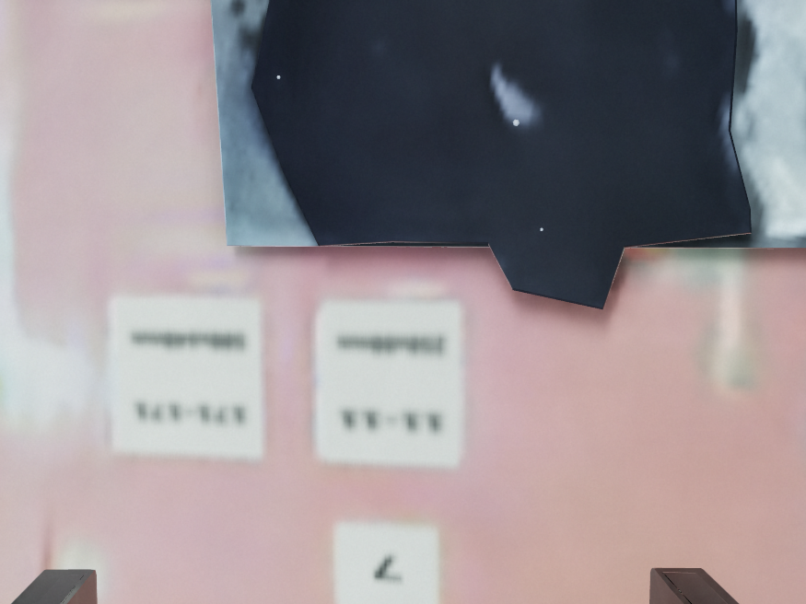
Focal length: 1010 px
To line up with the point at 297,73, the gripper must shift left.
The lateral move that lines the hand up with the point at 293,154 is 19 mm to the left.
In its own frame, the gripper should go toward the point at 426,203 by 15 mm to the right and 69 mm up.
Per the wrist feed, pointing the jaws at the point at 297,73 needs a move up.
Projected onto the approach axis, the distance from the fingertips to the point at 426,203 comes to 94 mm.
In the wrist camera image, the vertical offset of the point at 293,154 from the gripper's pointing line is 82 mm up.
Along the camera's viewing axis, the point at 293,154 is 262 mm out.
